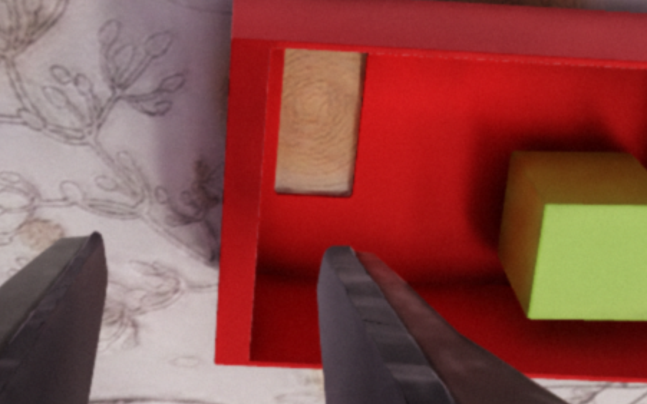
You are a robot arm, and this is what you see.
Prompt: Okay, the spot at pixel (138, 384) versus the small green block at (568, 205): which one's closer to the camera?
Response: small green block at (568, 205)

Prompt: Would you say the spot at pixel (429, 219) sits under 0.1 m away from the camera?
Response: No

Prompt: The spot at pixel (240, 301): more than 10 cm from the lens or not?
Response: Yes

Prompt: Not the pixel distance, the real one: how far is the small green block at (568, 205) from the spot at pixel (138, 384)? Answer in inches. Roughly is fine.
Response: 4

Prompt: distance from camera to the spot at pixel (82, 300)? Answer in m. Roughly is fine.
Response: 0.13

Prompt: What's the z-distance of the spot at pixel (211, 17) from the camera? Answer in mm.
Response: 187

